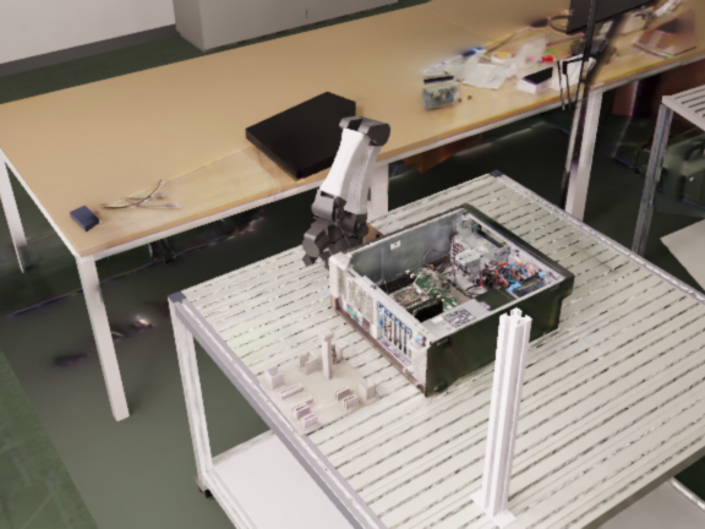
The camera sees pixel [564, 233] at a depth of 2.67m.
The camera sees the flat black case at [300, 136] at a depth of 3.27m.
Along the camera's viewing axis, pixel [203, 252] is 4.08m out.
The distance between the camera and the small box at [436, 92] comes out to 3.61m.
The open computer case at [446, 331] appears at a camera distance of 2.05m.
Measured from the camera, the parts holder tray at [293, 392] is 2.11m away.
